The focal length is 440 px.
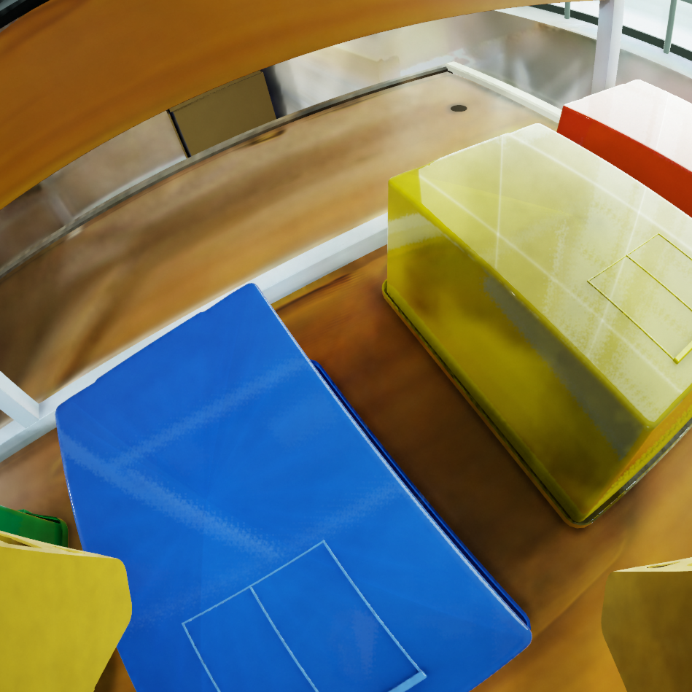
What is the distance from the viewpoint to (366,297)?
1.551ft

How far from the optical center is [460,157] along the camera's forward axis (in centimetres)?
35.2

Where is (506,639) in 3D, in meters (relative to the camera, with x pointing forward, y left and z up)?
(0.152, -0.064, -0.127)

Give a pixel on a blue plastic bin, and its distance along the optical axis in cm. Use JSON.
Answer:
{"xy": [306, 620], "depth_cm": 17.5}

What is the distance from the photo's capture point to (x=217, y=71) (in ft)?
0.974

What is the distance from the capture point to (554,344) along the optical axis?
0.238 metres

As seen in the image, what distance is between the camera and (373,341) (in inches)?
17.20

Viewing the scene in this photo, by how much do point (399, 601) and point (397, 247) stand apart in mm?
298

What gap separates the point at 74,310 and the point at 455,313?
1.731ft

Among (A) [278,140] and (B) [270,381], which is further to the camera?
(A) [278,140]

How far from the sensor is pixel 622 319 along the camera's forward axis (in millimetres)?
228

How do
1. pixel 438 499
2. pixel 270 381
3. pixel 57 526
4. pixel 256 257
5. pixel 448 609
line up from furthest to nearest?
pixel 256 257 → pixel 57 526 → pixel 438 499 → pixel 270 381 → pixel 448 609

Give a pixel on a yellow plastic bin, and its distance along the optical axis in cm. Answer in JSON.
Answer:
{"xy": [594, 278], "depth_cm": 25.0}

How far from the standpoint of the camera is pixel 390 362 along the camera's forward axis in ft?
1.375

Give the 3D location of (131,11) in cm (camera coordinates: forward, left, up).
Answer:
(23.0, 16.5, 23.6)

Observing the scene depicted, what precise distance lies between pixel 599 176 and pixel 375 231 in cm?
26.0

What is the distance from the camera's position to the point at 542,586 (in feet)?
0.901

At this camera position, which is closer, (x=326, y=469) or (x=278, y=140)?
(x=326, y=469)

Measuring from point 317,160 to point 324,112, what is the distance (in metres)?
0.185
